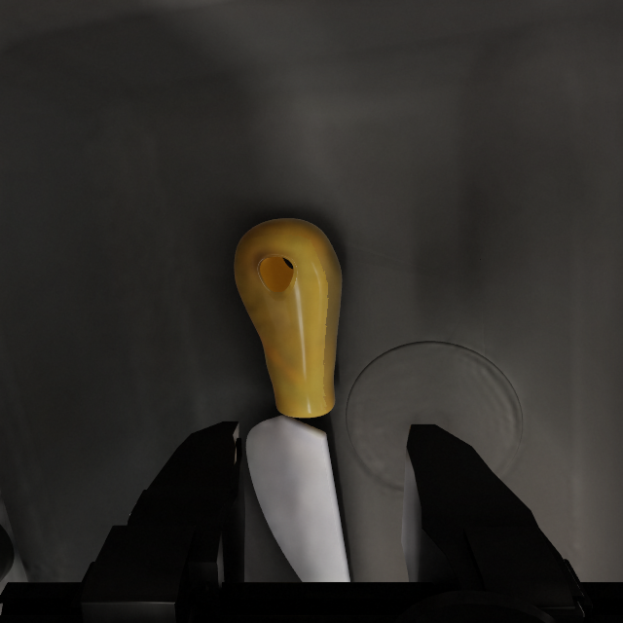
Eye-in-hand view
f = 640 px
(1) Which one is closer up, the knife located at x=285, y=310 or the surface at x=438, y=581?
A) the surface at x=438, y=581 B) the knife located at x=285, y=310
Solution: A
(2) how far is it the surface at x=466, y=465 to the knife located at x=285, y=310
A) 4.6in B) 2.5in C) 0.7in D) 1.4in
Solution: B
(3) What's the distance to the surface at x=220, y=617 from the camera position?
A) 2.4in B) 3.6in
Solution: B
(4) how much farther is the surface at x=466, y=465 compared to the surface at x=204, y=575
Solution: 1.0in.
(5) What's the camera's distance to the surface at x=285, y=491?
A) 4.1in B) 7.6in
Solution: B
(6) Camera distance of the surface at x=438, y=472?
A) 13.5in B) 4.5in C) 7.8in D) 23.4in
Solution: B
(7) Find the distance between the surface at x=438, y=472 and the surface at x=204, y=575.
A) 3.0in B) 5.1in C) 8.7in D) 1.8in
Solution: D
(8) Estimate the distance from the camera to the surface at x=254, y=584.
A) 2.0in B) 7.4in C) 3.8in
Solution: C
